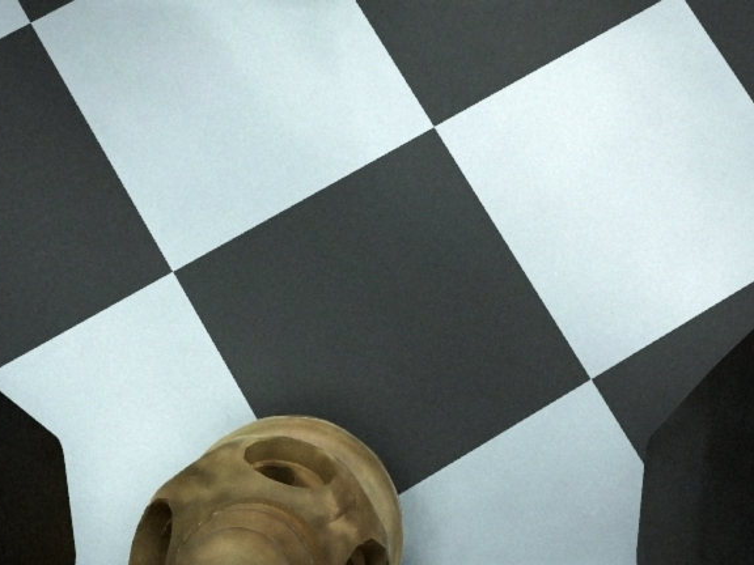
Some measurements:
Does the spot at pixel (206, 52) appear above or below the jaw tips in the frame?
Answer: Above.
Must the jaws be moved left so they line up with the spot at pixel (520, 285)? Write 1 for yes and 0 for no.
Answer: 0
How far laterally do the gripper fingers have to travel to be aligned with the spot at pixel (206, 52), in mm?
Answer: Left by 23 millimetres.
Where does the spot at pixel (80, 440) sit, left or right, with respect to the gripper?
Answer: Left.
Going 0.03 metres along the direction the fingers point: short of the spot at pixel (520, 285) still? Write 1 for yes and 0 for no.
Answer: 1
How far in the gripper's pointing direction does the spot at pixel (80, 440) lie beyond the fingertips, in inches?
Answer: Roughly 1.7 inches.
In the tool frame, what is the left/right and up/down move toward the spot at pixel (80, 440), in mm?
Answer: Left by 37 millimetres / down by 18 millimetres.
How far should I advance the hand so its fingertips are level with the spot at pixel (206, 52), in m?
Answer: Roughly 0.069 metres.
